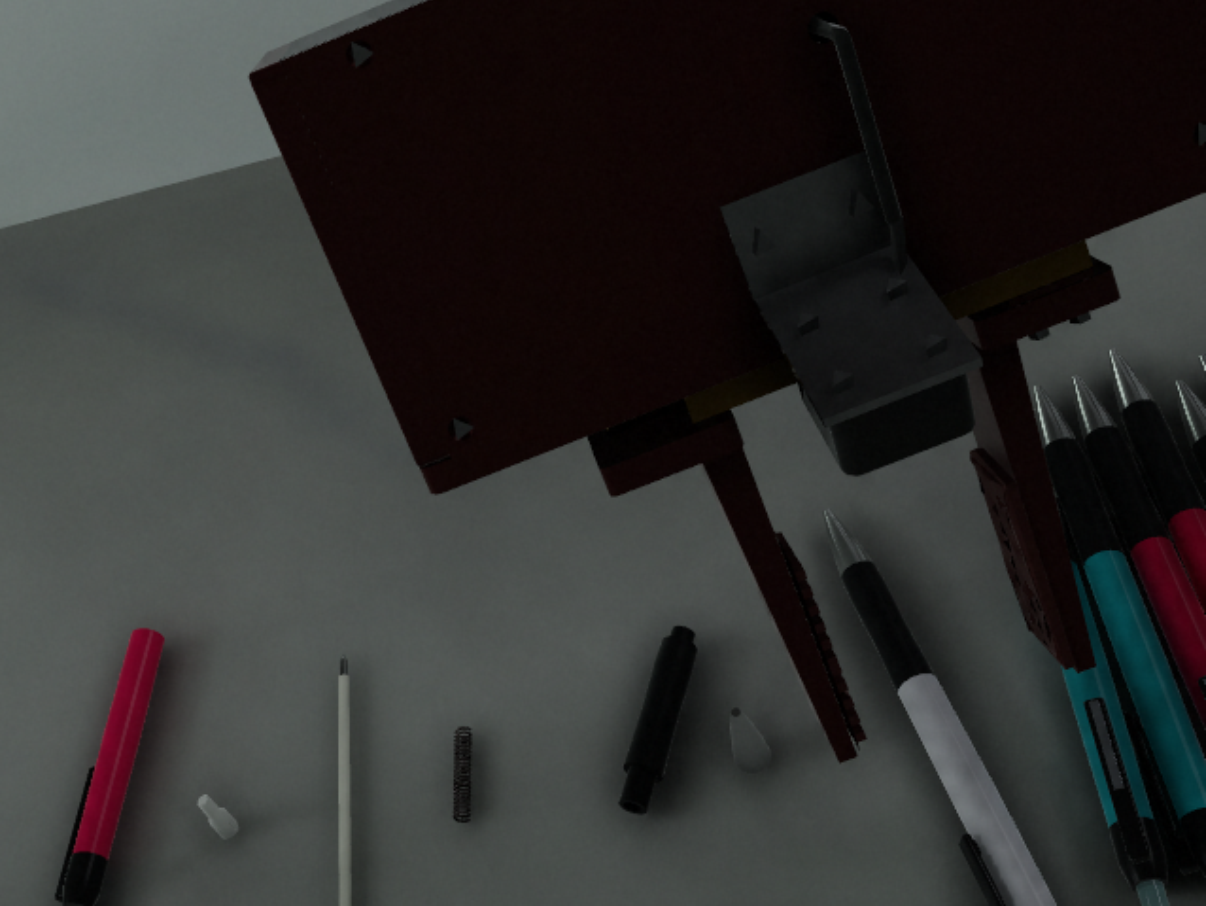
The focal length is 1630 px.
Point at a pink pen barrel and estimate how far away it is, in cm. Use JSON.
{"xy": [95, 797], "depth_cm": 42.5}
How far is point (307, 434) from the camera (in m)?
0.504
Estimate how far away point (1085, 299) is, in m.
0.297
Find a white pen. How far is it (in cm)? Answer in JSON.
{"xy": [985, 853], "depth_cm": 34.8}
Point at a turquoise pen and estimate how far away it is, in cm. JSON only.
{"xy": [1142, 683], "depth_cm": 36.0}
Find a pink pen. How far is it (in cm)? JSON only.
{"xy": [1171, 581], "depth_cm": 37.4}
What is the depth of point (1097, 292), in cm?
29.7
